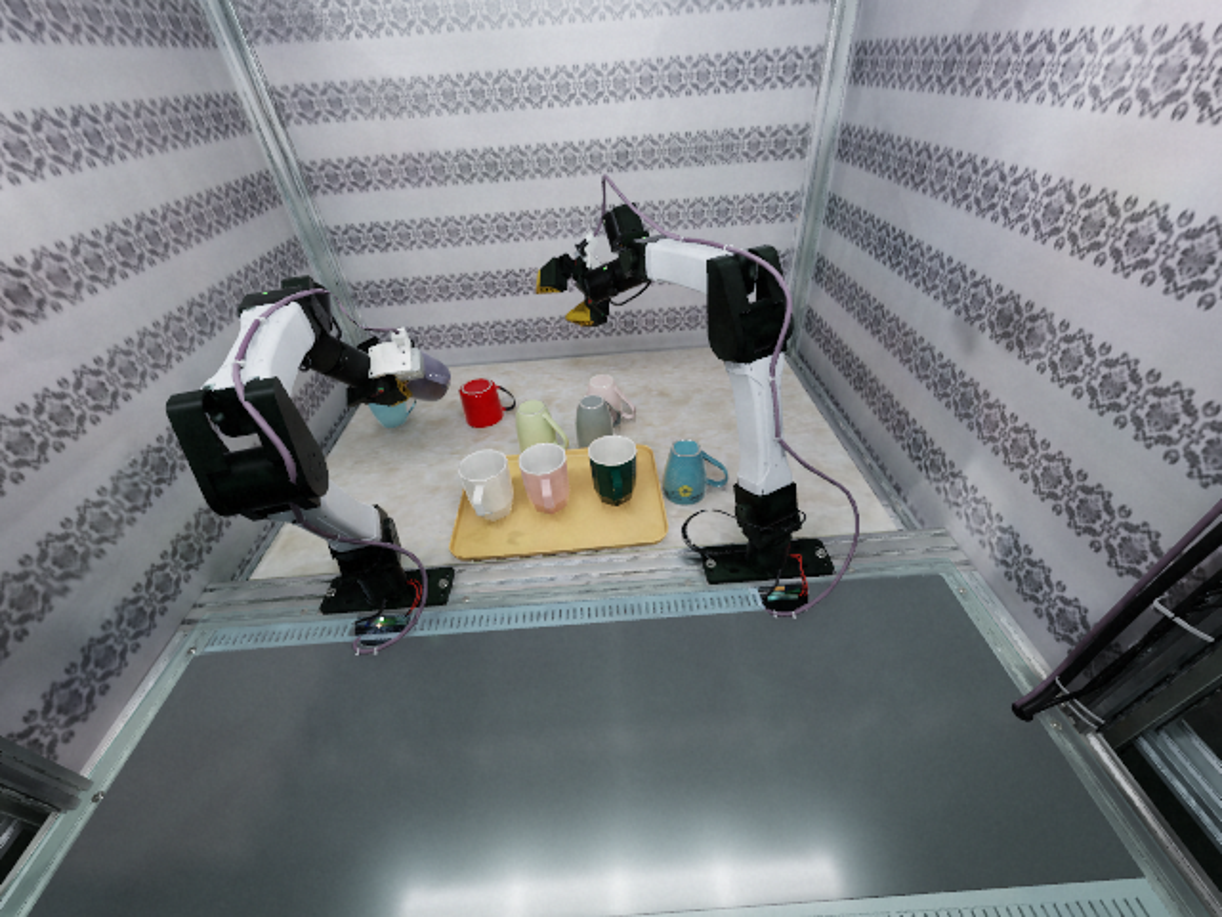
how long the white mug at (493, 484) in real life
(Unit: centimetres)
12.5 centimetres
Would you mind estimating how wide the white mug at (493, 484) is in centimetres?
8.3 centimetres
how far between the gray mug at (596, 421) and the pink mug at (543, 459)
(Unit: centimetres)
15.5 centimetres
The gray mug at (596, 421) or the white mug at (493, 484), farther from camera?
the gray mug
